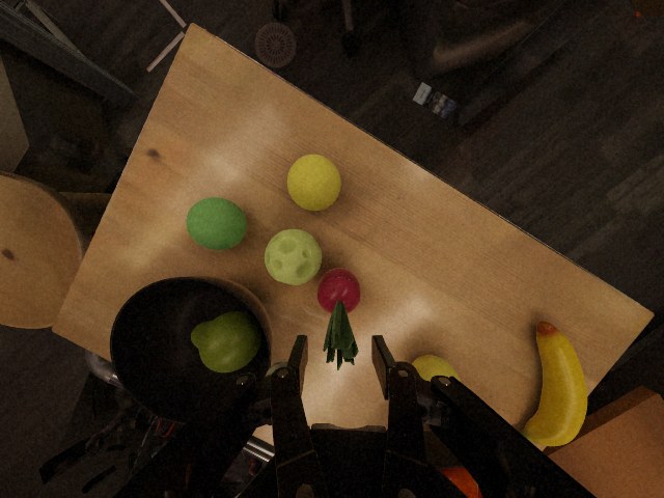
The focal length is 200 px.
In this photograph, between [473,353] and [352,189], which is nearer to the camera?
[352,189]

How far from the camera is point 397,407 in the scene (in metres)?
0.08

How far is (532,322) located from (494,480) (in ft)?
0.97

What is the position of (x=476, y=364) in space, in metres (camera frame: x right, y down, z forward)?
(0.205, 0.164, 0.277)

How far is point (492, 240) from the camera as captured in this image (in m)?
0.26

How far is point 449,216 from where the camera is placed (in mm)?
254

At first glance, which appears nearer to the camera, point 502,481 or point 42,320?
point 502,481

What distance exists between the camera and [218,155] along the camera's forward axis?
0.812 feet

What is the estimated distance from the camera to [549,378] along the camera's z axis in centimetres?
25.9

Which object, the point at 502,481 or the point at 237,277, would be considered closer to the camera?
the point at 502,481

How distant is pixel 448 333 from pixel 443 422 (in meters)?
0.21

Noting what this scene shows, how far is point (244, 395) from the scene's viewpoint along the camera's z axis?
91 mm

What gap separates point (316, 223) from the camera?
10.10 inches

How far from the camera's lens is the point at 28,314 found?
387 mm

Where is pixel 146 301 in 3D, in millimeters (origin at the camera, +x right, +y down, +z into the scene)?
(-210, 59, 222)

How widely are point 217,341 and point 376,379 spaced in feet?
0.71

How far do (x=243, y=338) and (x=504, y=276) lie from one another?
338mm
